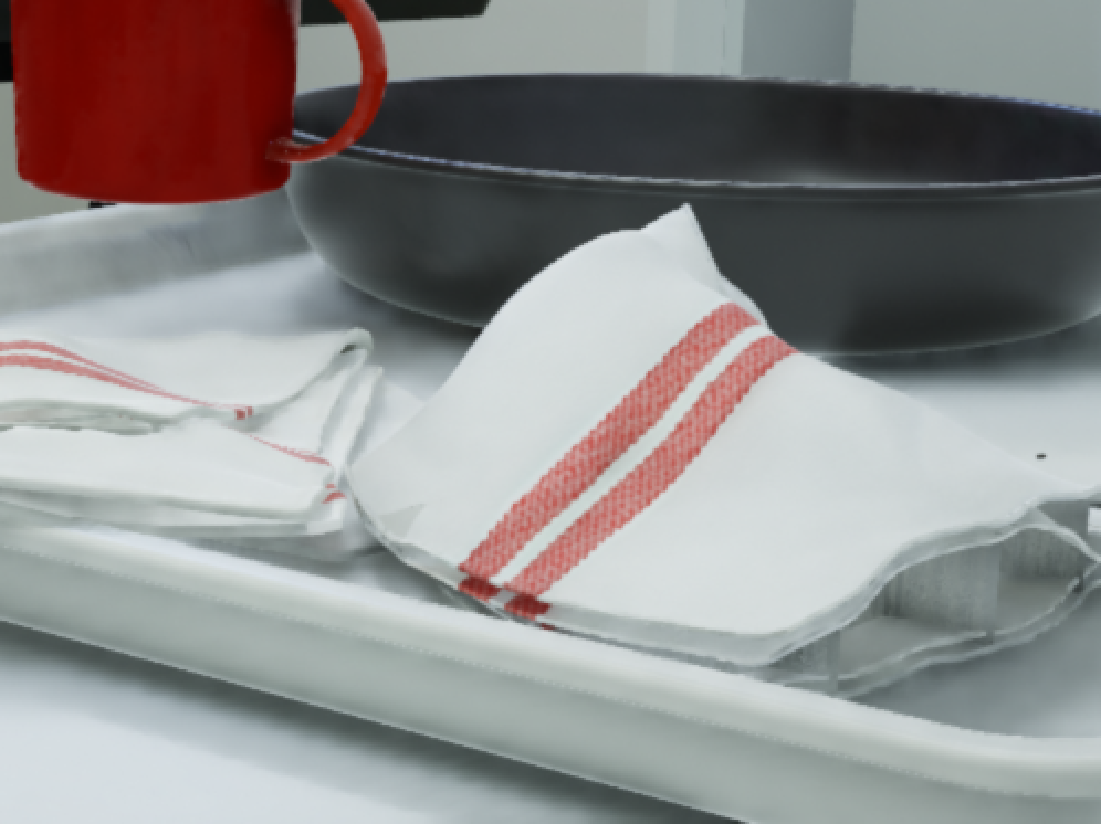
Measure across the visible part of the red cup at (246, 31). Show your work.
Physical size ≈ 10.1 cm
Endpoints: (13, 53), (377, 20)
Size in the image = √((377 - 13)² + (53 - 20)²) = 365 px
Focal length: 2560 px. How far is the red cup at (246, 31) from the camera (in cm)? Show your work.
Depth = focal length × physical size / size in the image = 2560 × 10.1 / 365 = 70.8 cm
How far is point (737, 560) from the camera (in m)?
0.454
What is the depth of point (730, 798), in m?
0.416
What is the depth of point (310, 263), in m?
0.883
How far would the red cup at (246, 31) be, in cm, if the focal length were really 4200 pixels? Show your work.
Depth = focal length × physical size / size in the image = 4200 × 10.1 / 365 = 116.2 cm
